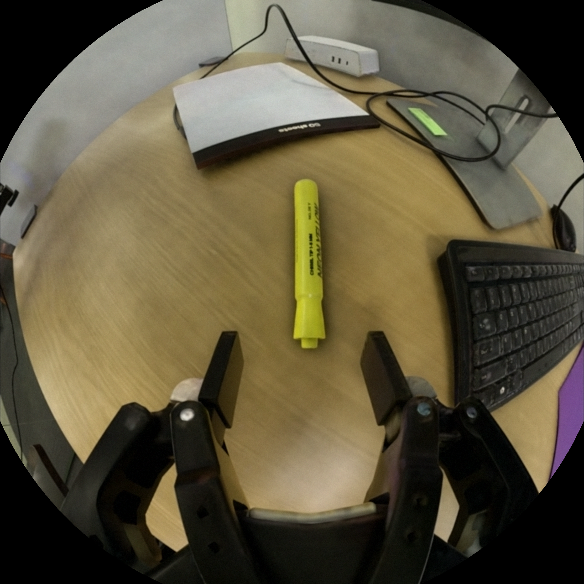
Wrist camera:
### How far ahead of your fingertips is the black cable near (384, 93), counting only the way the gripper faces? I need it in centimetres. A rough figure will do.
About 27 centimetres.

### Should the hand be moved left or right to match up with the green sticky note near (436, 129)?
Right.

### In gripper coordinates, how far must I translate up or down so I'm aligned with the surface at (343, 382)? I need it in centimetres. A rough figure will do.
Down 4 centimetres.

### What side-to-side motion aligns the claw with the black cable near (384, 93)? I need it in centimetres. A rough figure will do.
Right 14 centimetres.

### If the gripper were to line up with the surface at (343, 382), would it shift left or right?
Right.

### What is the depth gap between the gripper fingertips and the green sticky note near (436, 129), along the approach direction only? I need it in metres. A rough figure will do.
About 0.20 metres.

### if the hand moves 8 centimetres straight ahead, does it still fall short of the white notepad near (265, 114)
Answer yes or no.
Yes.

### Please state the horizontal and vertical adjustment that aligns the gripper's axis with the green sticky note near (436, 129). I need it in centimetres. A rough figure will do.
Right 19 centimetres, up 16 centimetres.

